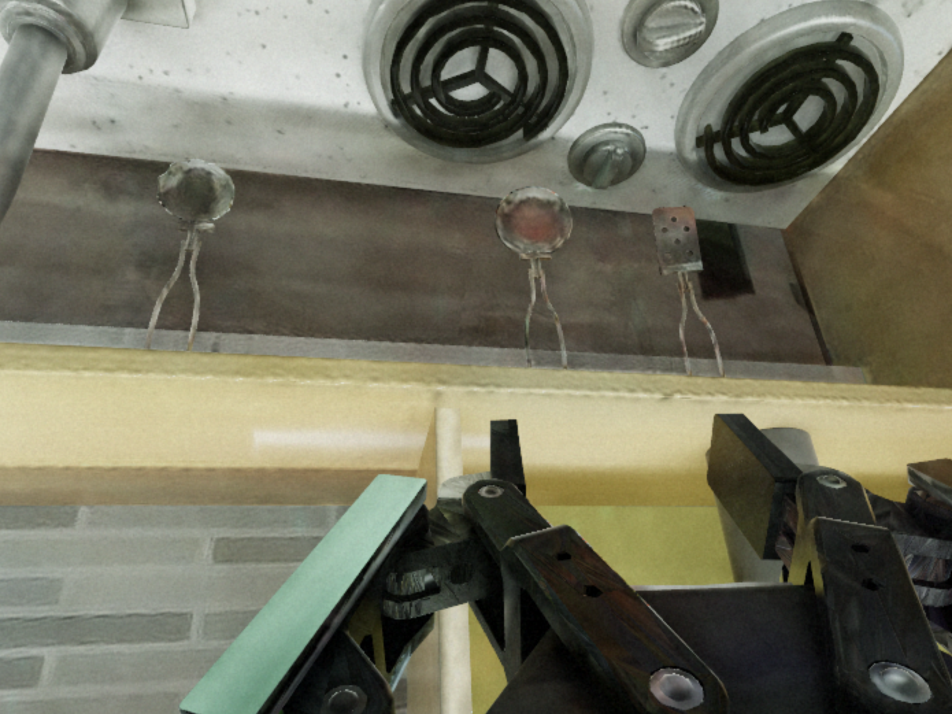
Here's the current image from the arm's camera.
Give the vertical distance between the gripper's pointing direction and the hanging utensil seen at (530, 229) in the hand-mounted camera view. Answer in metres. up by 0.035
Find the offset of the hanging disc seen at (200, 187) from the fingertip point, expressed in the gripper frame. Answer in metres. left by 0.195, then up by 0.061, then forward by 0.207
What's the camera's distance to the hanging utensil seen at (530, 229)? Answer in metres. 0.375
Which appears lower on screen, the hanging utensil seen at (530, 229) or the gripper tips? the gripper tips
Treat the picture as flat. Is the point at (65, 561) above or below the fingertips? below
